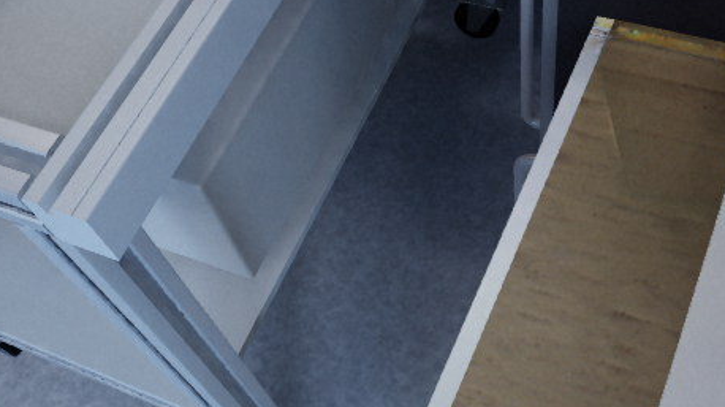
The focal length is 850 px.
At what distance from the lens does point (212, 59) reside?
0.45m

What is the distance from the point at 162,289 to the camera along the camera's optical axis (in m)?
0.53

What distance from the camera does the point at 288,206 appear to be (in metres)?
0.81

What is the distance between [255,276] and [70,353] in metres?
0.18

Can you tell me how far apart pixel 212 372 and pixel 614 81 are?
349mm

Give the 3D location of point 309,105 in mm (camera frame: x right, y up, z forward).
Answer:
(-50, 92, 792)

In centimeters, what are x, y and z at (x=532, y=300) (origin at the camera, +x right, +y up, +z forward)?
(9.2, -5.2, 45.9)

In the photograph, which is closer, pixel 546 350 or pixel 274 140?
pixel 546 350

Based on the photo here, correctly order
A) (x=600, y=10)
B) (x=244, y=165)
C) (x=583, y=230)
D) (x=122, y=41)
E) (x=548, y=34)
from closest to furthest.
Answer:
(x=583, y=230)
(x=122, y=41)
(x=600, y=10)
(x=548, y=34)
(x=244, y=165)

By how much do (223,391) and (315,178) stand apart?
0.852ft

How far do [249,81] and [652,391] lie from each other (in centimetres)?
41.8

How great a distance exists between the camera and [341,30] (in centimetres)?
81.2

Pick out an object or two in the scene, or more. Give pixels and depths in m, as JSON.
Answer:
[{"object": "long white strip", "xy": [444, 395], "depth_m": 0.439}]

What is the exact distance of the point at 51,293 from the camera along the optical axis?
2.671 feet

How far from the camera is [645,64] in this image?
53.2 centimetres

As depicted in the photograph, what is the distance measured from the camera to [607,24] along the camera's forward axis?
1.818 feet

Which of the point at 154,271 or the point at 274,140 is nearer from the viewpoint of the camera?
the point at 154,271

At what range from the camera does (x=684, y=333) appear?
0.31 m
